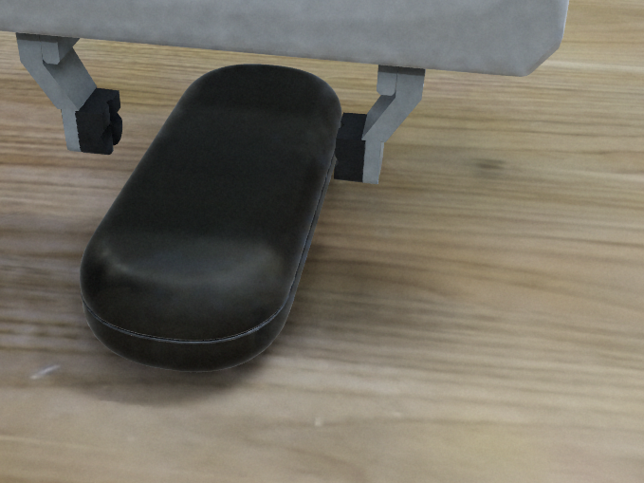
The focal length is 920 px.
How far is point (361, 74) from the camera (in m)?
0.442
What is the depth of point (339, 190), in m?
0.358
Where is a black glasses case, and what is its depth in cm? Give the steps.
Pixel: (232, 143)
Edges: (123, 187), (310, 244)
Apparent size = sqrt((310 - 123)^2 + (244 - 187)^2) = 195 px
Real size: about 6.3 cm
Depth = focal length * real size / apparent size = 920 * 6.3 / 195 = 29.7 cm
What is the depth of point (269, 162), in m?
0.306
